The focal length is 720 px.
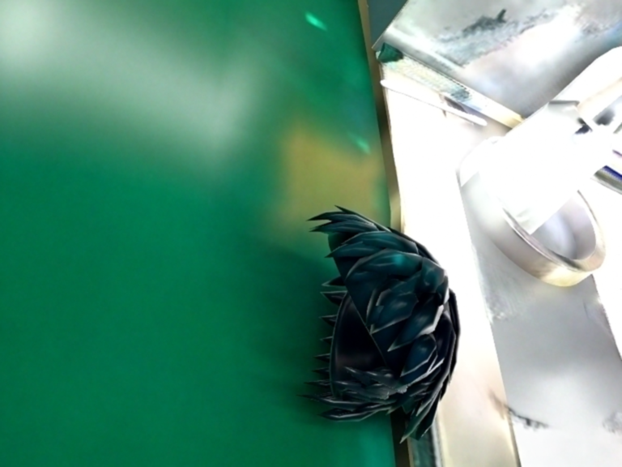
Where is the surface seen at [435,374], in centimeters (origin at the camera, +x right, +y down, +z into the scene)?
(3.6, 4.1, 21.1)

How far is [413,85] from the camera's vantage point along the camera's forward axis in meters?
0.40

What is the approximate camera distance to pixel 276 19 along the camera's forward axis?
374 mm

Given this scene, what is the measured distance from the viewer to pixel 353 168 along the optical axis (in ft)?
1.09

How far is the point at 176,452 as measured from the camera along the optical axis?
203 millimetres

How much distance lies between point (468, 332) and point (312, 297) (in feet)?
0.23

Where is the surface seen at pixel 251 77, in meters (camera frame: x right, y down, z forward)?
(-0.027, -0.072, 0.331)

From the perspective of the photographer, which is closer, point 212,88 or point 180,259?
point 180,259

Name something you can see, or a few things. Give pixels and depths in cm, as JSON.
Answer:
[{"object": "ring", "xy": [509, 243], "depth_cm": 33.8}, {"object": "white bottle", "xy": [518, 159], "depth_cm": 33.6}, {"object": "thin white rod", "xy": [396, 88], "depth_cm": 37.7}]

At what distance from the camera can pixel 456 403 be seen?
264 mm

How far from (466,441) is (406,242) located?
88mm

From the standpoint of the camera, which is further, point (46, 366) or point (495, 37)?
point (495, 37)

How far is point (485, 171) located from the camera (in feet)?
1.15

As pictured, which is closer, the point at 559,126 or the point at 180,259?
the point at 180,259

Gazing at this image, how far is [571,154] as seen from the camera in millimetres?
322

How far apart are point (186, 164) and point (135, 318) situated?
0.07 m

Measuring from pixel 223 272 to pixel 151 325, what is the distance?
37 mm

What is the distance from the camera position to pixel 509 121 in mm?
424
